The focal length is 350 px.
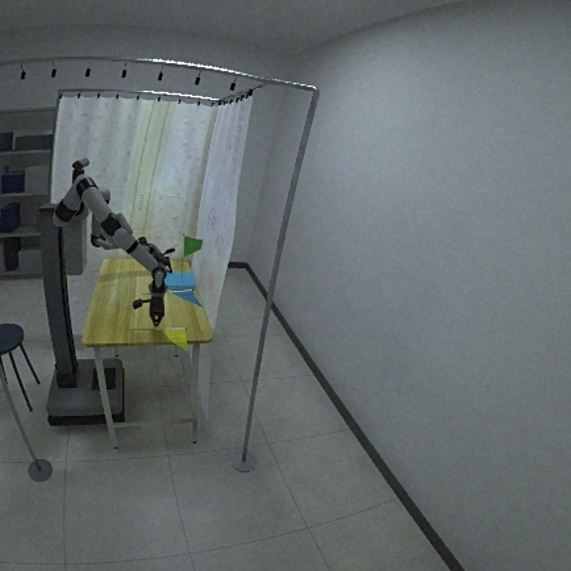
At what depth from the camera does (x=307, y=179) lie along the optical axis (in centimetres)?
294.9

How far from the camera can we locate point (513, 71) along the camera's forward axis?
1104 millimetres

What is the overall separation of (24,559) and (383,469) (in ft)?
6.595

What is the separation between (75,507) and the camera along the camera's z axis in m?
1.252

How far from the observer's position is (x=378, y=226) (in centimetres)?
201.0

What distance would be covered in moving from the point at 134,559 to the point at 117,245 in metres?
1.344

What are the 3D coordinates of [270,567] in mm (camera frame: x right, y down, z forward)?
(-110, 1242, 1198)

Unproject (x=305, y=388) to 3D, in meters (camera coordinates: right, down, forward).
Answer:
(0.144, 0.757, 2.489)

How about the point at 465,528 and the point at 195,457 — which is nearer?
the point at 465,528

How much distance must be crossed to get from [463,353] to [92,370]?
82.42 inches

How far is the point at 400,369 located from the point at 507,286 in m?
0.780

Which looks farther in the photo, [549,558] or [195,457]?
[195,457]

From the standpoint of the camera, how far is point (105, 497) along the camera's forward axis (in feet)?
4.448

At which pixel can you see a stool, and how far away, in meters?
[8,341], 1.580 meters

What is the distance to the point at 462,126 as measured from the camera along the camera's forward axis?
1407mm

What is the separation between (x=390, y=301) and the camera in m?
1.881

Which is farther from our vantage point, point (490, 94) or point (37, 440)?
point (37, 440)

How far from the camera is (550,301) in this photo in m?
1.002
